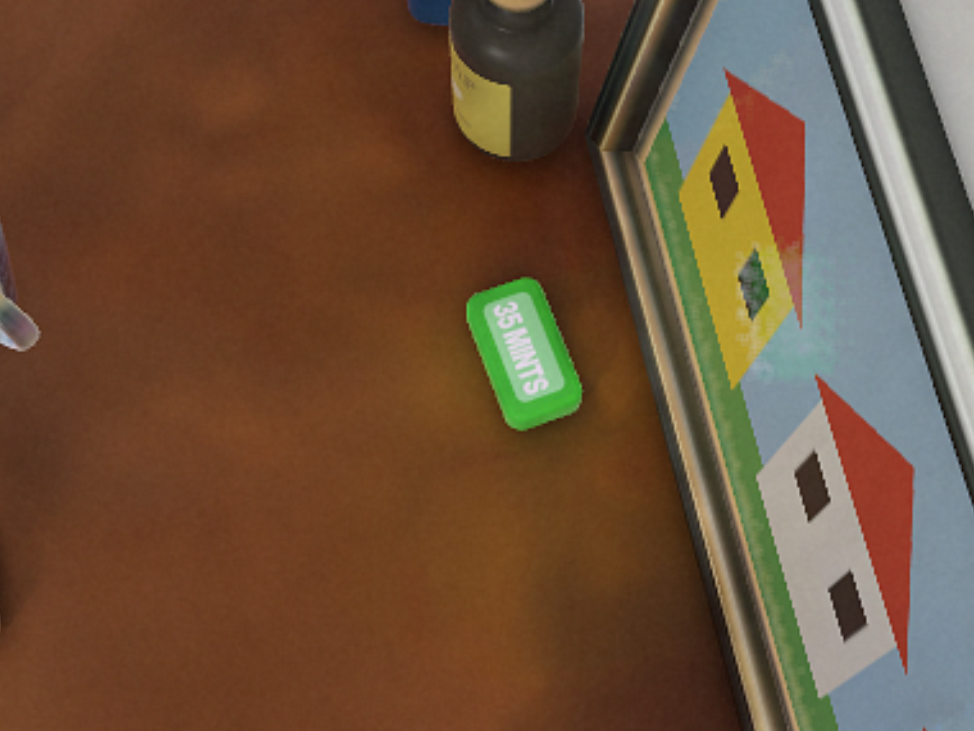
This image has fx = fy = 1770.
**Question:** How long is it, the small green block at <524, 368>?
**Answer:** About 81 mm.

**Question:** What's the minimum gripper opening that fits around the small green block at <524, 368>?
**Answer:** About 46 mm.

